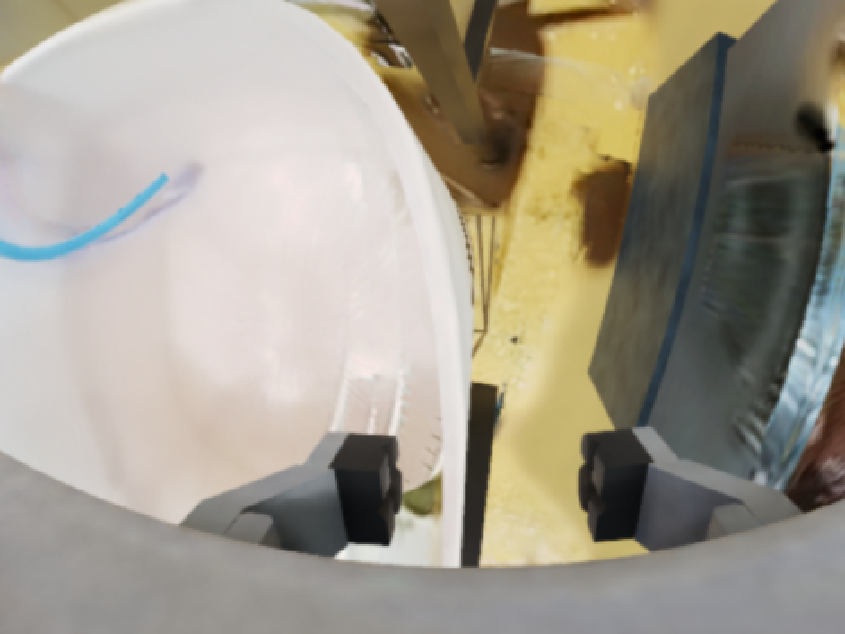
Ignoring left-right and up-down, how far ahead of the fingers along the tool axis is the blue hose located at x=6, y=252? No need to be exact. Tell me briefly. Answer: Something like 0.03 m.
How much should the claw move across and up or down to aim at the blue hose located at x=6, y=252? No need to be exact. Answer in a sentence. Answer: That's 0.22 m left and 0.05 m up.
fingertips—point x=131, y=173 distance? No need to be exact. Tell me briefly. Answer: approx 0.29 m
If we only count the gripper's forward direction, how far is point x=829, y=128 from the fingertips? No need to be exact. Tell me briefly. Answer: Something like 0.16 m.
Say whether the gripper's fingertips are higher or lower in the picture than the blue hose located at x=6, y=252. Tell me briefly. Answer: In the picture, the gripper's fingertips appear lower than the blue hose located at x=6, y=252.
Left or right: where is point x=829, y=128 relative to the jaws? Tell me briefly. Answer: Right, no doubt.
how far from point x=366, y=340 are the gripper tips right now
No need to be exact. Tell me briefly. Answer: About 0.21 m from point x=366, y=340.
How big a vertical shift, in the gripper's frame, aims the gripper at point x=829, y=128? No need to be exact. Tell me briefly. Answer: Around 0.13 m up, I think.
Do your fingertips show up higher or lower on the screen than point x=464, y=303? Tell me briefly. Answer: In the photo, the fingertips appear lower than point x=464, y=303.
